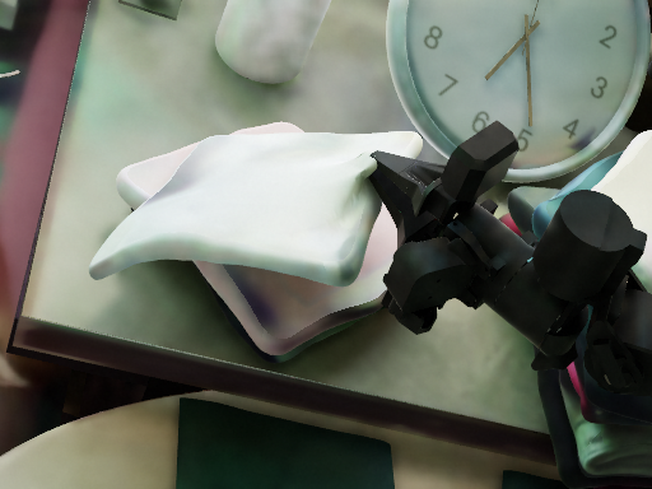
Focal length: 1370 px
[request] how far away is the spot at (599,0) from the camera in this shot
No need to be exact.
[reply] 5 feet
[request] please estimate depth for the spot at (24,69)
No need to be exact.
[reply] 5 feet
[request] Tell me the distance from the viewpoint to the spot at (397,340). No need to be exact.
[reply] 4 feet
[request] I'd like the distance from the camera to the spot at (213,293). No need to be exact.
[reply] 4 feet
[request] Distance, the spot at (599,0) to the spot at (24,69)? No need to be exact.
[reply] 2 feet
